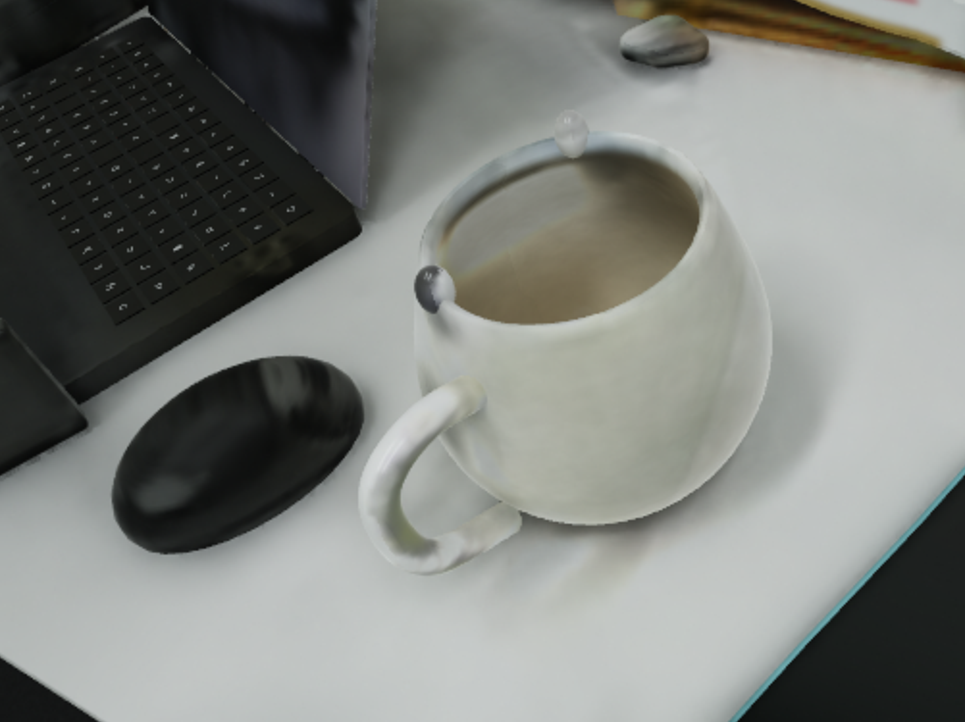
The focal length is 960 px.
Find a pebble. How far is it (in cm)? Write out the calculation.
Location: (652, 39)
Endpoints: (620, 41), (708, 41)
Span in the image = 708 - 620 = 88 px
Physical span ~ 4.6 cm
Depth = focal length * physical span / span in the image = 960 * 4.6 / 88 = 50.2 cm
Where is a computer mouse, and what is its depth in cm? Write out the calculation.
Location: (180, 503)
Endpoints: (119, 527), (347, 375)
Span in the image = sqrt((347 - 119)**2 + (527 - 375)**2) = 274 px
Physical span ~ 9.9 cm
Depth = focal length * physical span / span in the image = 960 * 9.9 / 274 = 34.7 cm
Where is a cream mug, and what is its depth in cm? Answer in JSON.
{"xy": [613, 389], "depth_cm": 26.3}
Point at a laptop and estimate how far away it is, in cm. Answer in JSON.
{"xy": [187, 228], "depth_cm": 47.0}
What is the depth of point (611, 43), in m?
0.528
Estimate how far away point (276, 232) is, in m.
0.453
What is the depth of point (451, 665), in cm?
30.7
